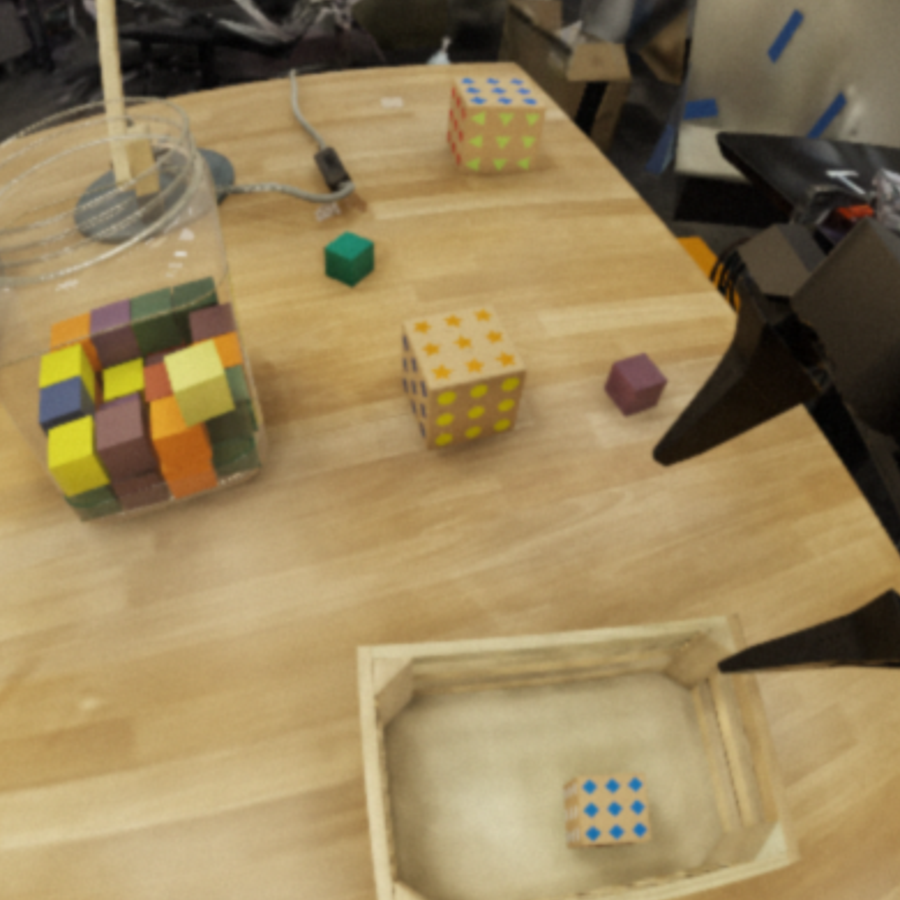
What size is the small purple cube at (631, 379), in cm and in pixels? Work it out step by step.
Actual span ~ 3.7 cm
Endpoints: (617, 360), (652, 407)
Span in the image = sqrt((652 - 617)**2 + (407 - 360)**2) = 59 px
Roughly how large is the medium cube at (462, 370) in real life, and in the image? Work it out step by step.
Actual span ~ 7.3 cm
Endpoints: (448, 311), (479, 438)
Span in the image = sqrt((479 - 448)**2 + (438 - 311)**2) = 131 px
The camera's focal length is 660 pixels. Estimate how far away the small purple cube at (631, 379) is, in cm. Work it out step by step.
Depth = focal length * actual span / span in the image = 660 * 3.7 / 59 = 41.4 cm
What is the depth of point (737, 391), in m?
0.239
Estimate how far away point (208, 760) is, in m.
0.255
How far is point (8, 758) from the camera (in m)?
0.228
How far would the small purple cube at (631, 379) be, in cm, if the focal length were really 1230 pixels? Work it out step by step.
Depth = focal length * actual span / span in the image = 1230 * 3.7 / 59 = 77.1 cm
